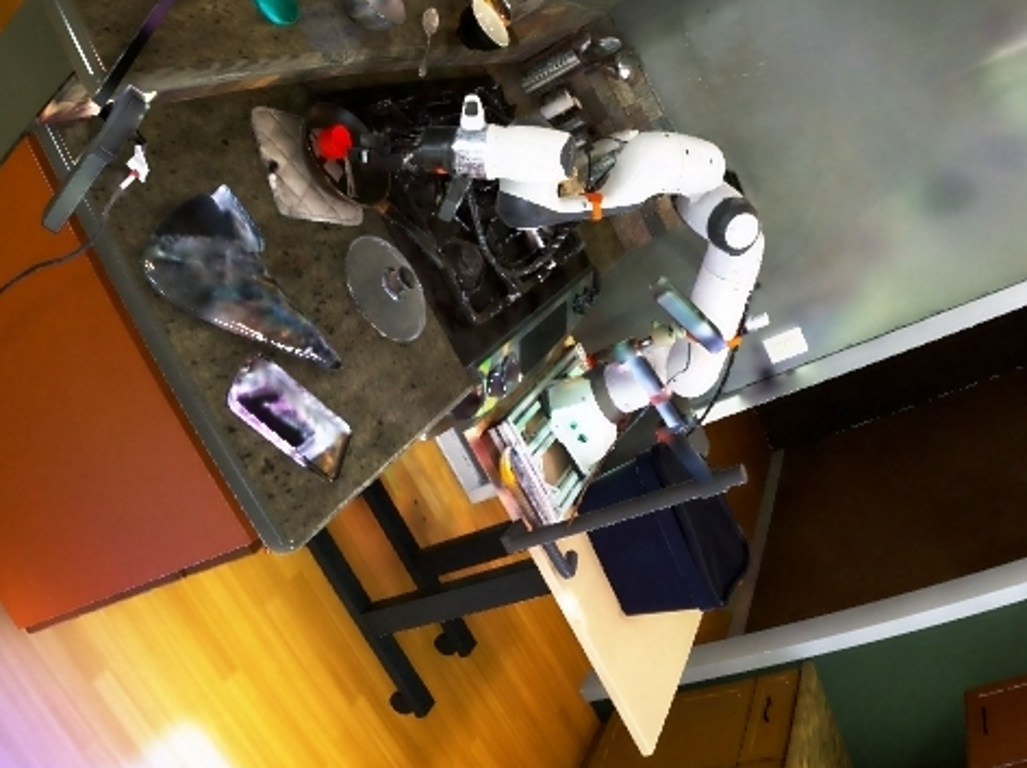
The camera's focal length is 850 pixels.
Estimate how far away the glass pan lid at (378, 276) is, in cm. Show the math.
Physical size ≈ 19.4 cm
Edge pixels: (358, 236), (411, 342)
Size in pixels = √((411 - 358)² + (342 - 236)²) = 119 px
Depth = focal length · physical size / size in pixels = 850 · 19.4 / 119 = 138.6 cm
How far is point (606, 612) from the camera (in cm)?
182.9
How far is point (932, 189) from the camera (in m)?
1.957
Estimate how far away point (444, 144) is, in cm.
125.0
